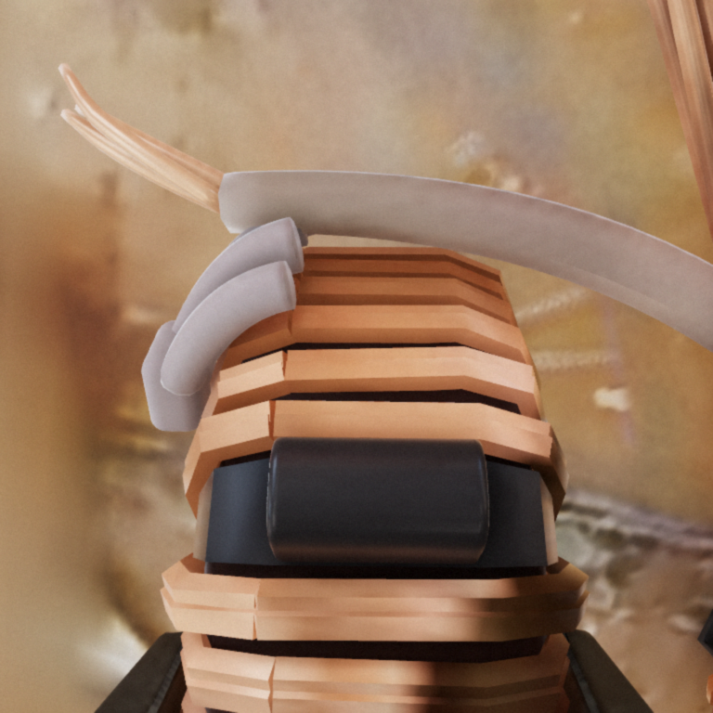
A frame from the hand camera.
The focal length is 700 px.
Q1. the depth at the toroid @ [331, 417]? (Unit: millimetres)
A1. 75 mm

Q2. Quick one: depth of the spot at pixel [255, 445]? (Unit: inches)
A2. 3.0 in

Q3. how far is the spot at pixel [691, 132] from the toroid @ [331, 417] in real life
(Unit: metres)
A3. 0.057 m

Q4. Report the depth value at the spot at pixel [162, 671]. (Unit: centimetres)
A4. 8.4 cm

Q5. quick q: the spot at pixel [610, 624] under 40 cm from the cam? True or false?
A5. true

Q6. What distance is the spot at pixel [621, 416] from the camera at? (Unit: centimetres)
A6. 22.4 cm

